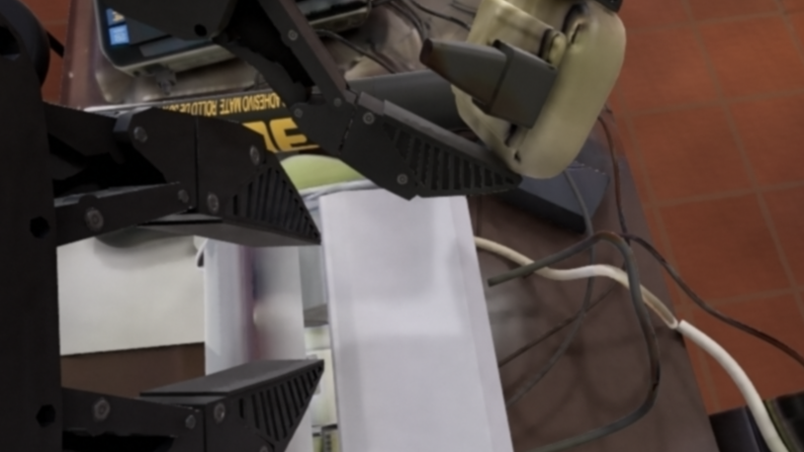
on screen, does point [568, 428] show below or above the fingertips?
below
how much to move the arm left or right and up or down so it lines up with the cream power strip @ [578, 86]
110 millimeters right, 82 millimeters up
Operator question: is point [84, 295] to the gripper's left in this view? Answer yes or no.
yes
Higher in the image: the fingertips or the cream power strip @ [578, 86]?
the cream power strip @ [578, 86]
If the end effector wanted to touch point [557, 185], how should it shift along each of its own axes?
117 millimeters right, 90 millimeters up, 237 millimeters forward
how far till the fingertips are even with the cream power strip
roughly 8 millimeters
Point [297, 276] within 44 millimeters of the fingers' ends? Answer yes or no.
no
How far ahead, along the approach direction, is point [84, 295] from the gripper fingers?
roughly 197 millimeters
